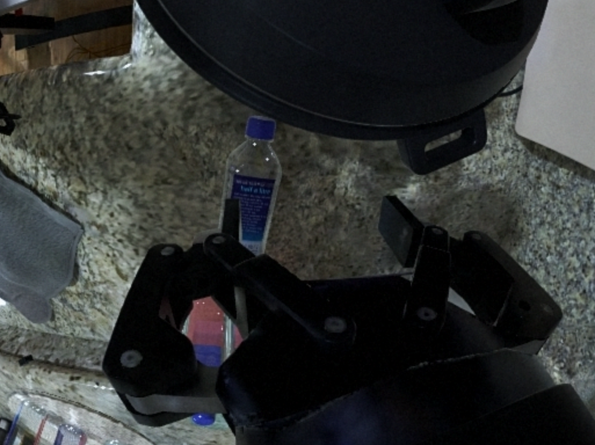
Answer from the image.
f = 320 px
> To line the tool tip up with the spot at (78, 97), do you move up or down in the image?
up
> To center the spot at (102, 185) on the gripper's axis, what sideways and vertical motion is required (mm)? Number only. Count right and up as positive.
(-228, -65)
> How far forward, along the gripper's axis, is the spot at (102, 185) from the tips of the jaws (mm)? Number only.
213
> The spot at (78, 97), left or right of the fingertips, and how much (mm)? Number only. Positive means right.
-242
